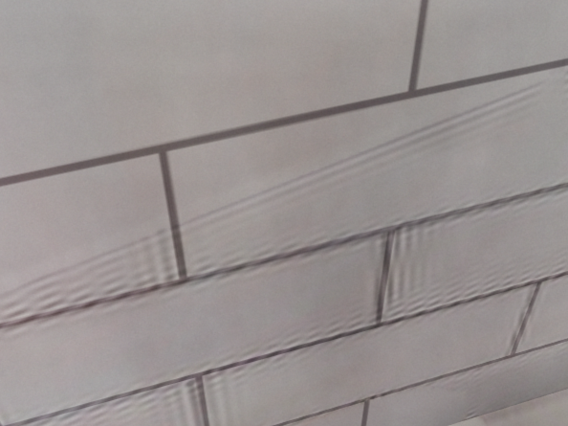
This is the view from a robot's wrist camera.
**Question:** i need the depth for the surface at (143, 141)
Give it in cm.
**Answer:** About 12.3 cm.

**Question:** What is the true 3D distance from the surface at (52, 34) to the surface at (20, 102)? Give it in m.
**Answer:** About 0.013 m.

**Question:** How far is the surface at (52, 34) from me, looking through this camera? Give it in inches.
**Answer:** About 4.1 in.

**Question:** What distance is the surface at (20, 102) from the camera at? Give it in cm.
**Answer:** About 11.0 cm.

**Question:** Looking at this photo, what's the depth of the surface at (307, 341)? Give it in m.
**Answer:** About 0.185 m.

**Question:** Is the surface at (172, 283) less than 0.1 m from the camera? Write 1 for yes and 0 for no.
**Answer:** 0

